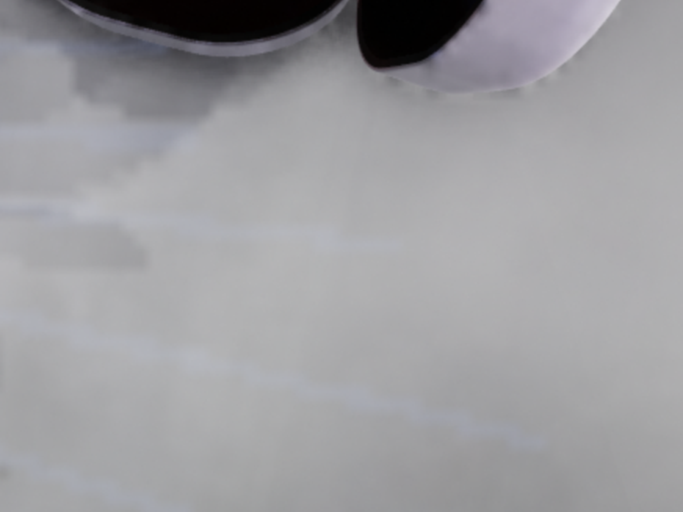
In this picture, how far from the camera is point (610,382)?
20.6 cm
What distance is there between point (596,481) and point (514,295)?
4.0 cm
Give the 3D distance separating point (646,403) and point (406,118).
7.2 cm
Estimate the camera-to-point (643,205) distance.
20.5 cm
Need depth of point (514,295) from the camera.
20.5 cm
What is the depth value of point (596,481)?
20.6 cm
